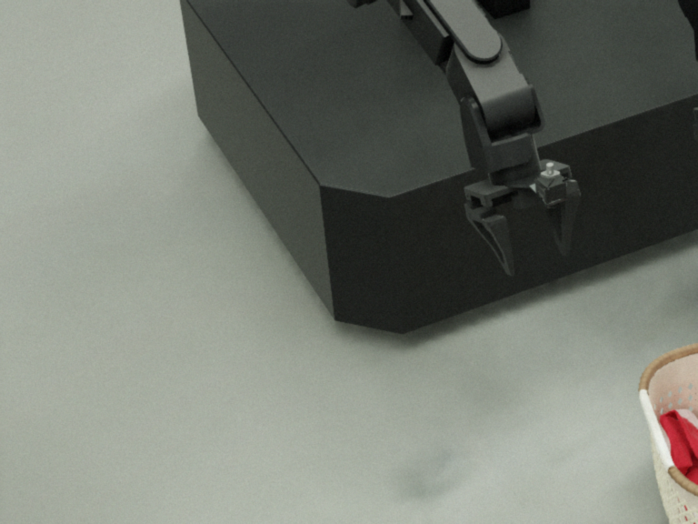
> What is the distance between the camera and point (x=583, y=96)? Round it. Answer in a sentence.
The camera is 238 cm from point (x=583, y=96).
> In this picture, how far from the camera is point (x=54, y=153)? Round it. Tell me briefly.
About 279 cm.
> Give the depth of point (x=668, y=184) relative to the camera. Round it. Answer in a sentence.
I'd say 243 cm.
